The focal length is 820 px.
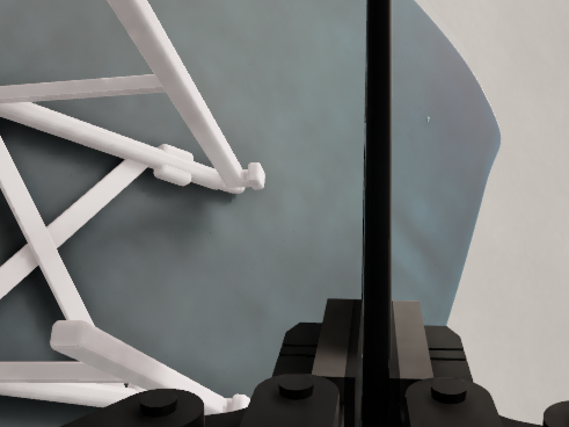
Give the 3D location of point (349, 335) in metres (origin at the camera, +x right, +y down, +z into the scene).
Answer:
(0.011, 0.020, 0.137)

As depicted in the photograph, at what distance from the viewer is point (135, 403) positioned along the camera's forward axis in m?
0.113

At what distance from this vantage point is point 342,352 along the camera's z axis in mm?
130

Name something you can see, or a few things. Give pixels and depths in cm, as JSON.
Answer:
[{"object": "white folding stand", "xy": [179, 168], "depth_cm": 49.9}]

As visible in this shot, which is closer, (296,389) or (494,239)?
(296,389)

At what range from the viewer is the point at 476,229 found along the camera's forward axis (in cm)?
197.3

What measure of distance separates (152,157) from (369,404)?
1.246 feet

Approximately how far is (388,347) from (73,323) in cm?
18.0

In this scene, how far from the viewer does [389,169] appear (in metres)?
0.139

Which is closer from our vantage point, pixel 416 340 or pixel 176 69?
pixel 416 340

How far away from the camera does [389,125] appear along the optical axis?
14.2cm

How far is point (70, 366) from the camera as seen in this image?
14.32 inches

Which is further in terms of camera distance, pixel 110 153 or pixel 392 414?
pixel 110 153

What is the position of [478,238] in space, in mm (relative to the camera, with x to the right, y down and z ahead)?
(472, 61, 1967)

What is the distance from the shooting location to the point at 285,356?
139 mm

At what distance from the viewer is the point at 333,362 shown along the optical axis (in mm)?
127

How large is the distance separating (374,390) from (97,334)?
0.186m

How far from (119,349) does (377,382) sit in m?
0.203
